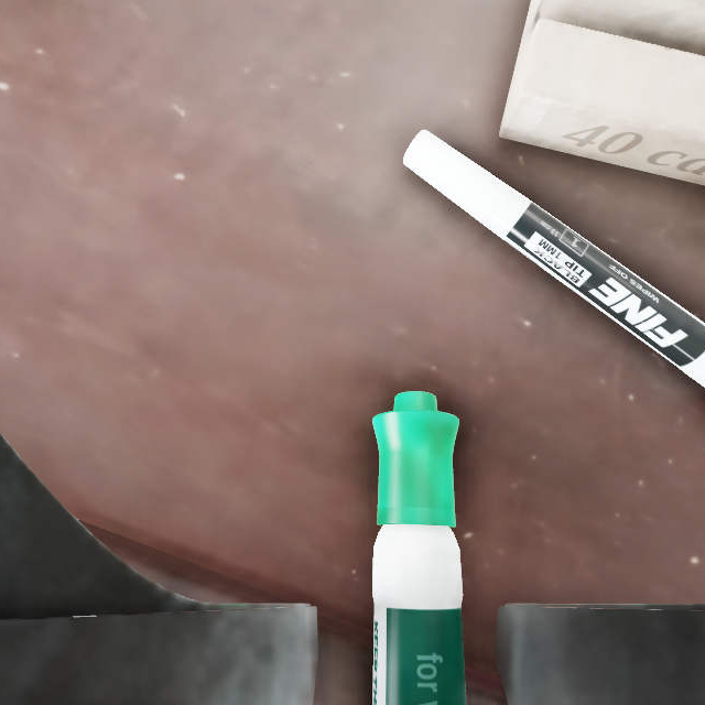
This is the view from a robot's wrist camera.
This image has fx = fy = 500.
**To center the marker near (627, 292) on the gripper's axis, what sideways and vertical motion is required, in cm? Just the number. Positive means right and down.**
(4.8, -5.9)

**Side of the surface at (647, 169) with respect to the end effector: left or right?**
right

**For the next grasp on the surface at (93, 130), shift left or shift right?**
left

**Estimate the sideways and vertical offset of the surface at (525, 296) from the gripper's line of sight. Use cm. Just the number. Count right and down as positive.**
(3.0, -5.7)

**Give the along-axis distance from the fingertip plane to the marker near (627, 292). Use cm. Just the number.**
2.9

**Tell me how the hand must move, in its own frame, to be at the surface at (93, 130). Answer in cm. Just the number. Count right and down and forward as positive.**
(-7.4, -9.5, 5.3)

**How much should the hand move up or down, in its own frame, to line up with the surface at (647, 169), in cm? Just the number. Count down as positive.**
-8.6

